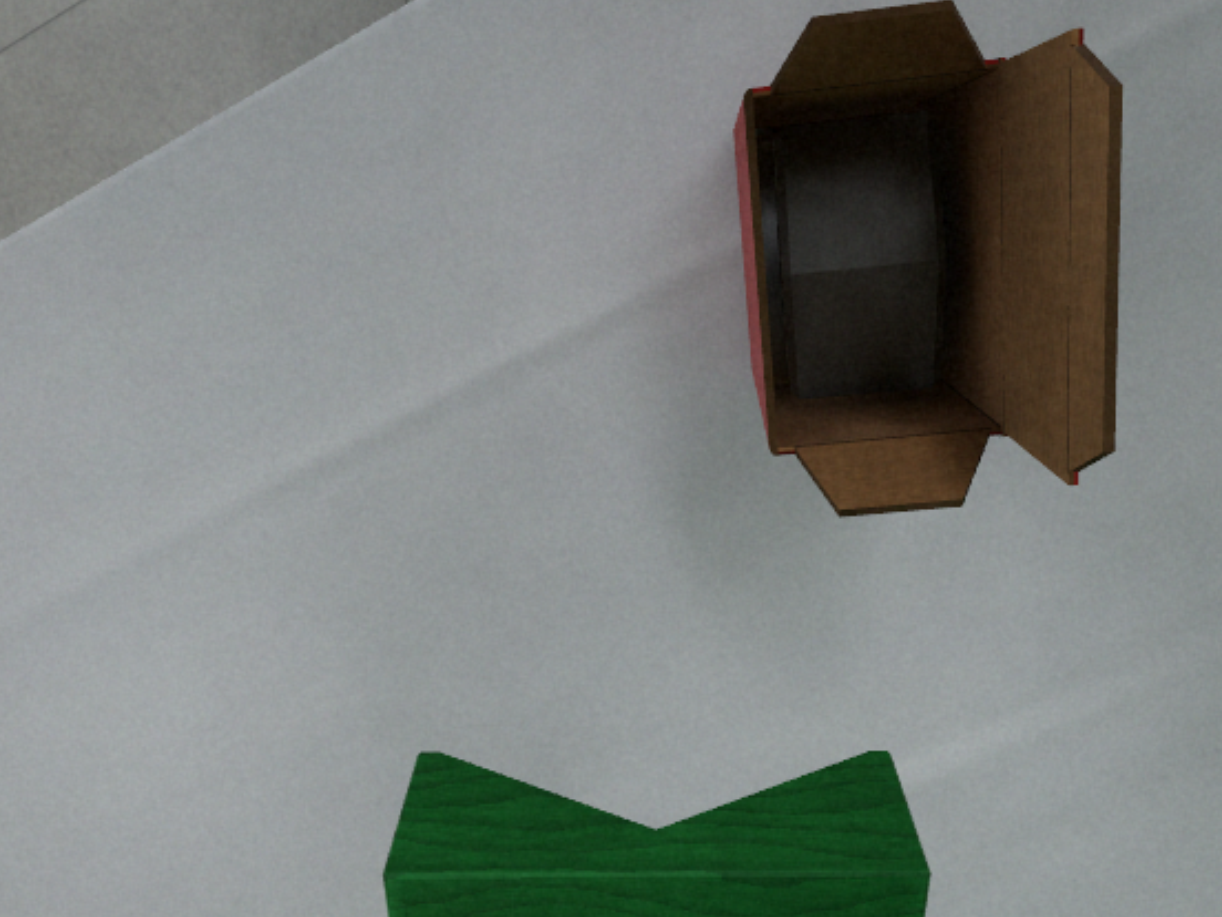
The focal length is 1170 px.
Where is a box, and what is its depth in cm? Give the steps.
Location: (1026, 295)
Edge pixels: (919, 2), (958, 507)
Apparent size = √((958 - 919)² + (507 - 2)²) = 507 px
Physical size ≈ 12.2 cm
Depth = focal length × physical size / apparent size = 1170 × 12.2 / 507 = 28.2 cm
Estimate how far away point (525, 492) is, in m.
0.512
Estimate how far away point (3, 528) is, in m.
0.532
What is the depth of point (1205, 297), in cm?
46.9
